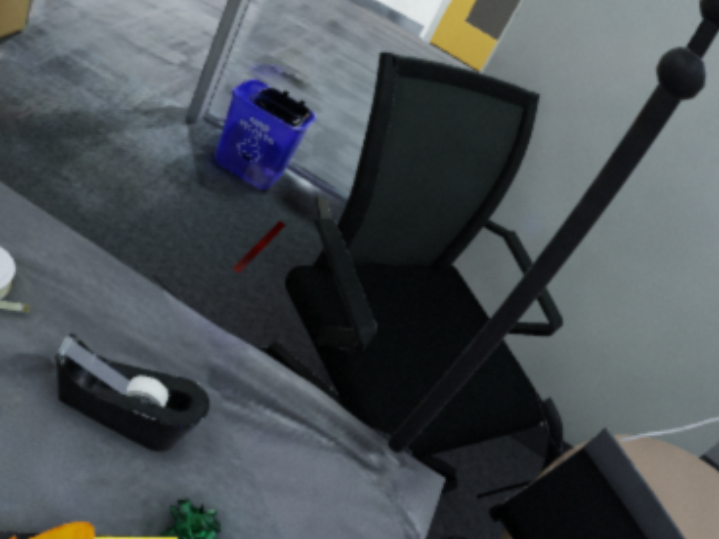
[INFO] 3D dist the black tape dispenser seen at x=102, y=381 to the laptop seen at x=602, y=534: 0.7 m
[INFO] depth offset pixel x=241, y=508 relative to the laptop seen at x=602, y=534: -0.2 m
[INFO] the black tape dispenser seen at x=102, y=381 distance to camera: 0.6 m
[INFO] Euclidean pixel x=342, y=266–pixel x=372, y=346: 0.2 m
